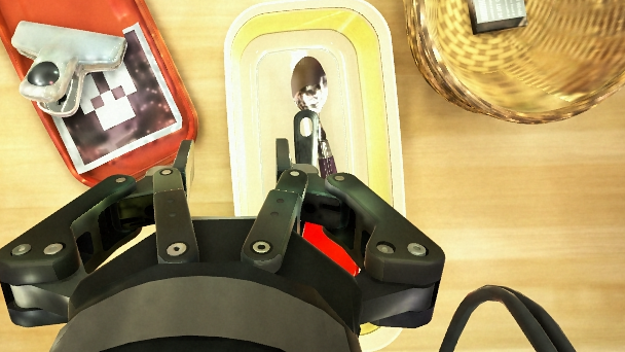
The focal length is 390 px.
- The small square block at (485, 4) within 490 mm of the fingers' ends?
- yes
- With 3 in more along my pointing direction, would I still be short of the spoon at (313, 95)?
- yes
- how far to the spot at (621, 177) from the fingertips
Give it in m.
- Looks like 0.343 m.
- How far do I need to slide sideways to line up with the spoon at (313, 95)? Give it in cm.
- About 5.8 cm to the right.
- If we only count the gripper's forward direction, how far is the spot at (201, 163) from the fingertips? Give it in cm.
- About 10.2 cm along the axis.
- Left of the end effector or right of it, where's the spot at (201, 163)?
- The answer is left.
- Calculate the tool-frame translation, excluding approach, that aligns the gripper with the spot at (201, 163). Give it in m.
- Go 0.035 m to the left and 0.056 m down.
